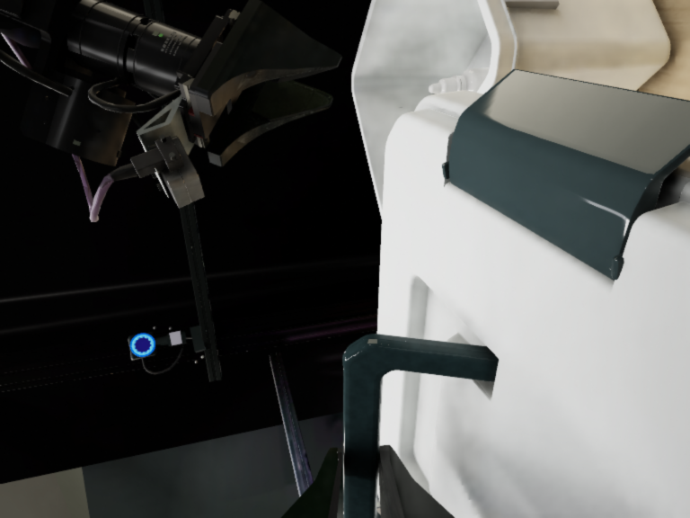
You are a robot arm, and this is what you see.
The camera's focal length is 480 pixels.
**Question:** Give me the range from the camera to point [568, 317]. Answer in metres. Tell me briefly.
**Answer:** Measured from the camera, point [568, 317] is 0.114 metres away.

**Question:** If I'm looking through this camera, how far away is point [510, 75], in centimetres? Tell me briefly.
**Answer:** Point [510, 75] has a depth from the camera of 14.5 centimetres.

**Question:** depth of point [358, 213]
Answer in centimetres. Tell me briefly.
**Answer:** Looking through the camera, point [358, 213] is about 180.9 centimetres away.

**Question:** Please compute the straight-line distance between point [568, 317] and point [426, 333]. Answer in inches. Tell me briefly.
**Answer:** As the crow flies, point [568, 317] to point [426, 333] is 3.9 inches.

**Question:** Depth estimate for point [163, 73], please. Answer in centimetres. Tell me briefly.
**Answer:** Seen from the camera, point [163, 73] lies at a depth of 38.0 centimetres.

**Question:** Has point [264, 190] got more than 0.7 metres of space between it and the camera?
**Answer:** Yes

